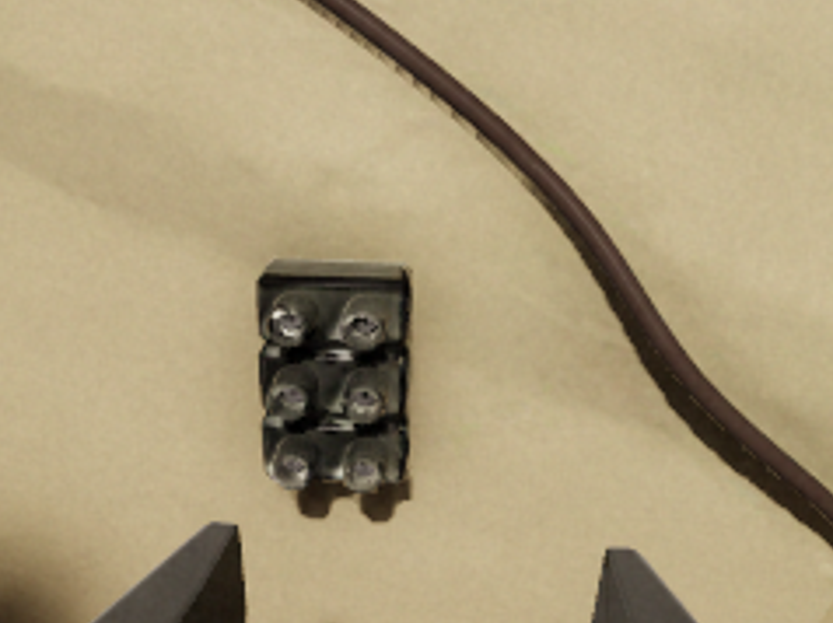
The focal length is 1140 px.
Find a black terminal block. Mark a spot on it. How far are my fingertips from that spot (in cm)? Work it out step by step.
Where the fingertips would meet: at (419, 584), depth ≈ 10.9 cm
Black terminal block: at (351, 313), depth ≈ 14.7 cm
Ahead = object depth − fingertip depth = 14.7 − 10.9 = 3.8 cm
Right of the fingertips ≈ -1.1 cm
Down from the fingertips ≈ -2.6 cm
Straight-line distance = √(ahead² + right² + down²) = √(3.8² + (-1.1)² + (-2.6)²) = 4.7 cm
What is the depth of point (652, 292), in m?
0.16
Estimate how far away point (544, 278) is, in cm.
16.3
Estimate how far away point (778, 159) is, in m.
0.16
